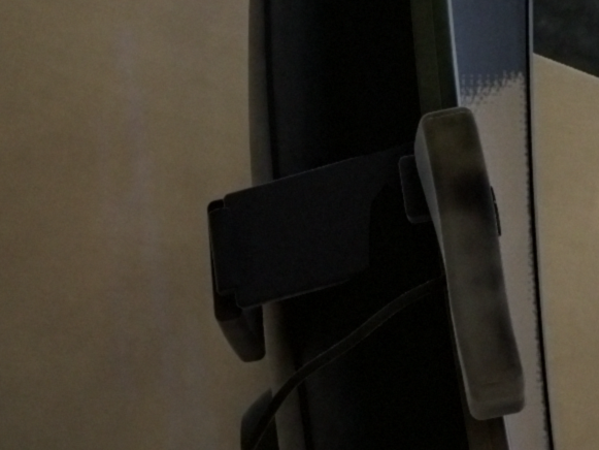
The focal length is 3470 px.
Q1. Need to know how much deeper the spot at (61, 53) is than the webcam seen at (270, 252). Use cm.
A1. 58.2 cm

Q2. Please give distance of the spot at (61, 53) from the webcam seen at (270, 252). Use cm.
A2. 59.7 cm

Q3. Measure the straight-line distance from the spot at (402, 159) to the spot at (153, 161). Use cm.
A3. 59.7 cm

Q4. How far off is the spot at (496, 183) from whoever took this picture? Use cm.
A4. 117.4 cm

